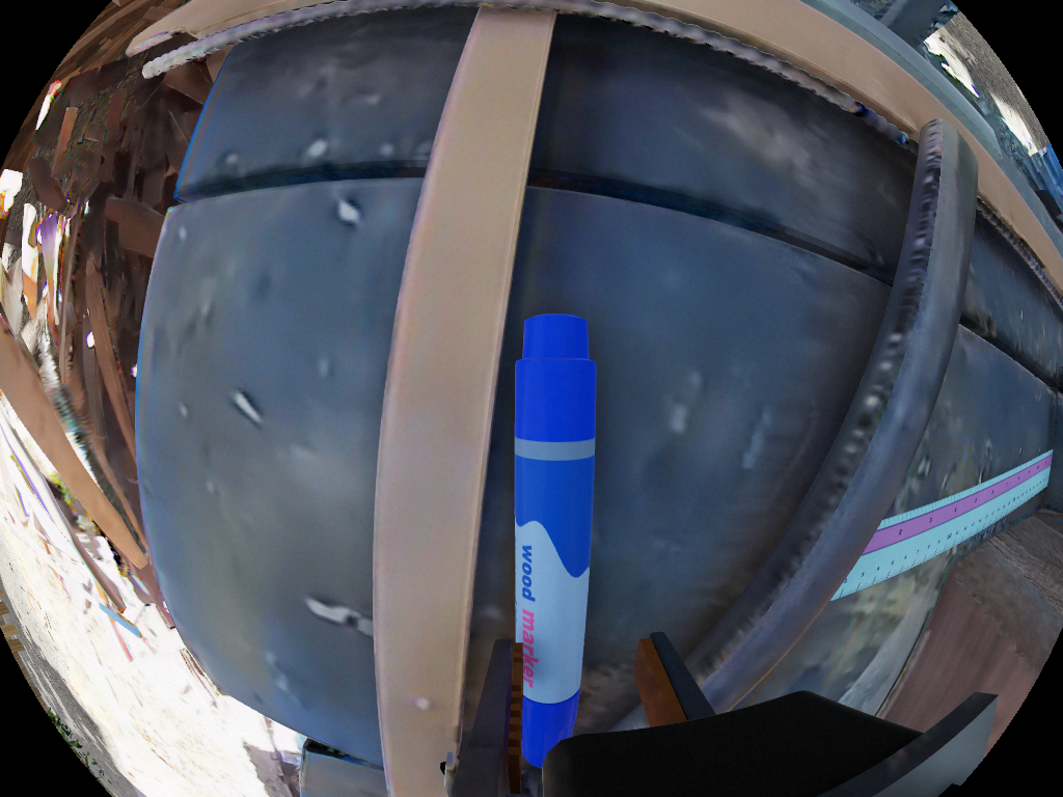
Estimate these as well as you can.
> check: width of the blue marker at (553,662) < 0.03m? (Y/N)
Y
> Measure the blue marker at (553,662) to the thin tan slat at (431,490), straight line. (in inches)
around 2.2in
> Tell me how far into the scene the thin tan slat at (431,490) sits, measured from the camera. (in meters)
around 0.094m
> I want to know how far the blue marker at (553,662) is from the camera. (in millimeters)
around 87mm
